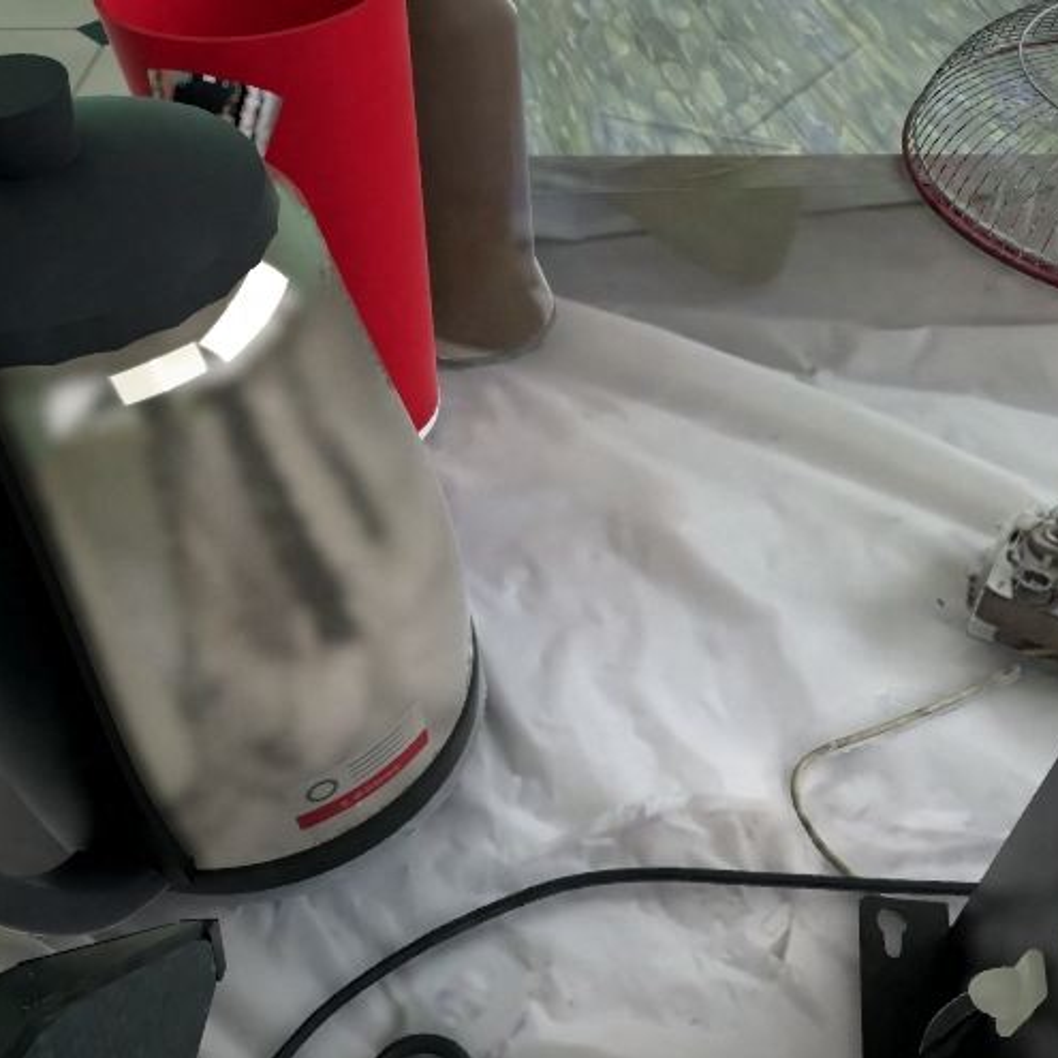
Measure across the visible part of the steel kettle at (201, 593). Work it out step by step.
Real span ≈ 25.8 cm
Endpoints: (201, 75), (201, 895)
Apparent span = 895 - 75 = 820 px
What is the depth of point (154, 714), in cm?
33.2
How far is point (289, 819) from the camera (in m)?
0.38
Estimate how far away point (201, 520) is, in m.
0.30
